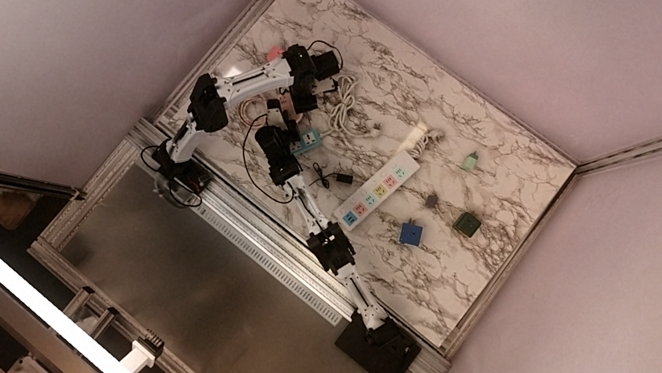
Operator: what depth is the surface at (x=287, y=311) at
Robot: 1.2 metres
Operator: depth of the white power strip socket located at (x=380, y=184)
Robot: 1.3 metres
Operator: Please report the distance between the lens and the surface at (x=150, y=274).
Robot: 1.3 metres
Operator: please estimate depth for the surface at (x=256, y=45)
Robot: 1.4 metres
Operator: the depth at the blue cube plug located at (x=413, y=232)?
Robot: 1.2 metres
